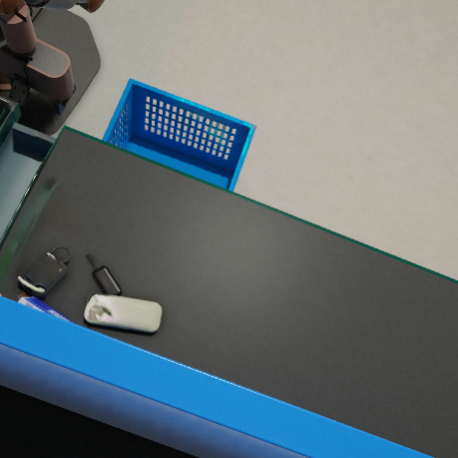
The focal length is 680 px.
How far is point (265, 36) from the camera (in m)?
2.151
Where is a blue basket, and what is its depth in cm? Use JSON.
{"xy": [192, 162], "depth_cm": 196.4}
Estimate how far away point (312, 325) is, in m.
0.954
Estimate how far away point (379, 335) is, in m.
0.967
